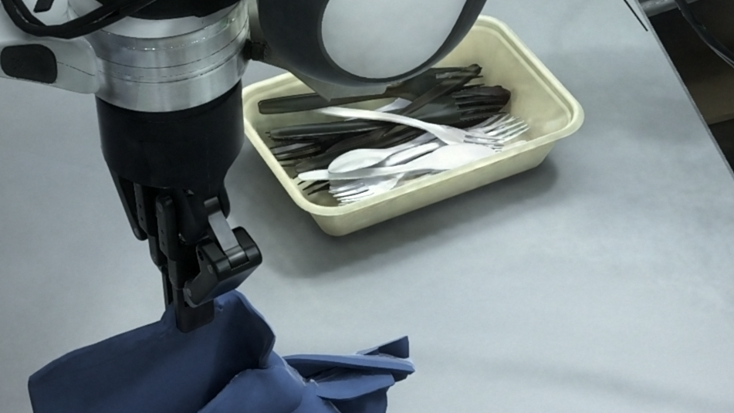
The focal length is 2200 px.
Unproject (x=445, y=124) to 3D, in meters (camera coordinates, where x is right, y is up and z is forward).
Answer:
(0.056, 0.058, 1.571)

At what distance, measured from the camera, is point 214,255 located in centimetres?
112.9

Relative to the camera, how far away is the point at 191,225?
3.736ft

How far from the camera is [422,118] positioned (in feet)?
5.159

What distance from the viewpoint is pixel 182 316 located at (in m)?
1.212

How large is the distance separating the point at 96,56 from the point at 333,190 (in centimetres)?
47.6

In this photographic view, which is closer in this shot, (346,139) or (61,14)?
(61,14)

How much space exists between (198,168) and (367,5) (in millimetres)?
195

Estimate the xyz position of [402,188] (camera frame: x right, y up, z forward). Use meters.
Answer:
(0.024, 0.012, 1.478)

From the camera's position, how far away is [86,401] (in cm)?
123.6

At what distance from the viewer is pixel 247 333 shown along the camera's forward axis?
1.266m

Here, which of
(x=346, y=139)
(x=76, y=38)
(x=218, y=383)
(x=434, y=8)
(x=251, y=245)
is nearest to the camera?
(x=434, y=8)

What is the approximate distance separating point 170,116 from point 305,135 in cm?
46.1

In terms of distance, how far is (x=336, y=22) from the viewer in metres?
0.956

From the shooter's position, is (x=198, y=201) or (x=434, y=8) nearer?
(x=434, y=8)

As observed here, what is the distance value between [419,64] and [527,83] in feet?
1.989

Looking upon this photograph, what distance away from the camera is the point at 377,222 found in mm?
1521

